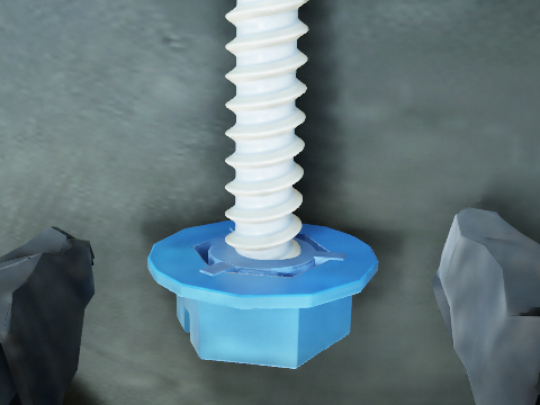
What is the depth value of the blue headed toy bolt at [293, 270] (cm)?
~8.9 cm.
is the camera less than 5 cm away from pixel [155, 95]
No.
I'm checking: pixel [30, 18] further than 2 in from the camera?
Yes.
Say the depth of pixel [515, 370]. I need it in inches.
~2.9 in.
